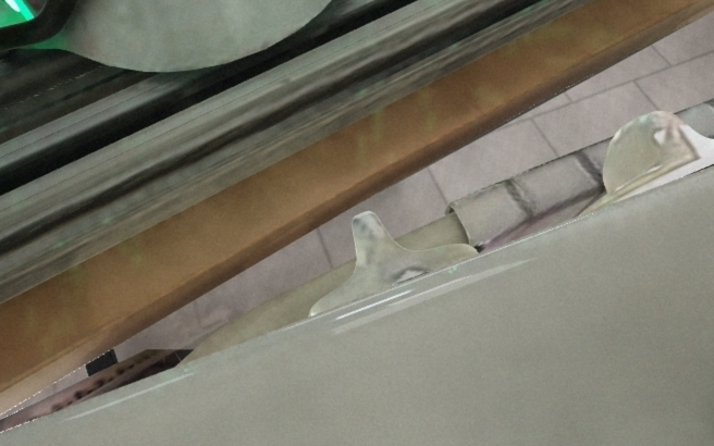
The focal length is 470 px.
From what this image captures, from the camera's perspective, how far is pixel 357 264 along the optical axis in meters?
0.120

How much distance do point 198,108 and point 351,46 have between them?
0.219 ft

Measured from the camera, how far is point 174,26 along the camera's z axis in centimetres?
17.0

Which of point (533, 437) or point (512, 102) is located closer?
point (533, 437)

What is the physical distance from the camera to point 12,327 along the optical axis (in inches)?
7.44

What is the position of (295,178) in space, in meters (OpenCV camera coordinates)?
(-0.028, -0.020, 0.215)

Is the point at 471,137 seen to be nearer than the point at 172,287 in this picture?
No

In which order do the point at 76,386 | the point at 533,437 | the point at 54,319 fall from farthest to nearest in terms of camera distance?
the point at 76,386 → the point at 54,319 → the point at 533,437

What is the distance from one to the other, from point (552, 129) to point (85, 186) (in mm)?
1201

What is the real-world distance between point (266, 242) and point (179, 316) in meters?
0.900

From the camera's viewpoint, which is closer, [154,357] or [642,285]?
[642,285]

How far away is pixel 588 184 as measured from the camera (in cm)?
22.6

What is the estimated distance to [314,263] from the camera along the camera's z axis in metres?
1.057

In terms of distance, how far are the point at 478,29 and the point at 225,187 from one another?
0.479 ft

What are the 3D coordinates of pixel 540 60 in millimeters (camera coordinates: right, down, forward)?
(93, -83, 240)

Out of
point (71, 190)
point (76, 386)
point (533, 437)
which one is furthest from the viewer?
point (76, 386)

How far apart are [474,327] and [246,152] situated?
162mm

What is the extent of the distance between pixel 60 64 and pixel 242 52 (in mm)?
90

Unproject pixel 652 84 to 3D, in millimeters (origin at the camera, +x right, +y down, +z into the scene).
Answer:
(774, -364, 1245)

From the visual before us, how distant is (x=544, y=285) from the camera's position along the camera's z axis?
6.3 cm

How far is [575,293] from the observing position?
0.062 metres

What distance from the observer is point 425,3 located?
0.205m

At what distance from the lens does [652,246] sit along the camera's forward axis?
0.211 ft
